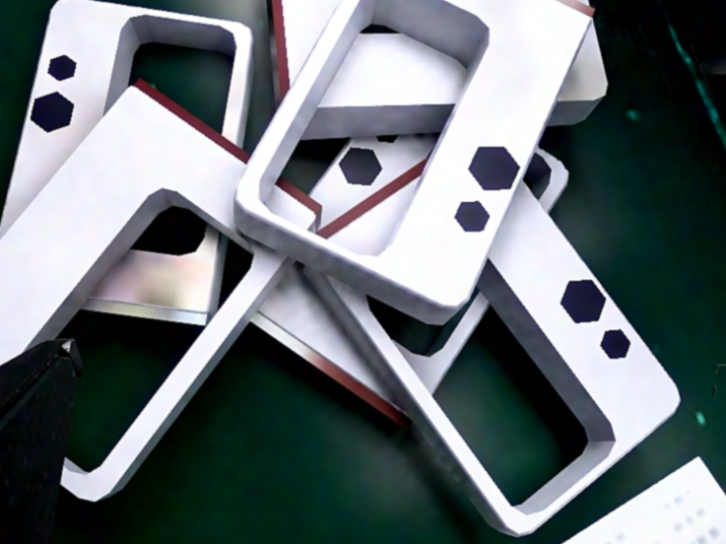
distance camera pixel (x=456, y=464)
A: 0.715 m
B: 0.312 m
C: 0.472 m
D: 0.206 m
D: 0.206 m
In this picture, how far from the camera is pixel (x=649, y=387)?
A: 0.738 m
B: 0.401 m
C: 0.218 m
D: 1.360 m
C: 0.218 m
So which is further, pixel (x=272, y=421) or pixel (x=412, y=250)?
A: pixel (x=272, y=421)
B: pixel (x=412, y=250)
A: pixel (x=272, y=421)
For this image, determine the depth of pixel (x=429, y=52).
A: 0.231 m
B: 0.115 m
A: 0.231 m
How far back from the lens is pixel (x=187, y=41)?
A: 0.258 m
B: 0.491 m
A: 0.258 m
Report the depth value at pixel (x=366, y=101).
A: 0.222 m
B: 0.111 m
A: 0.222 m
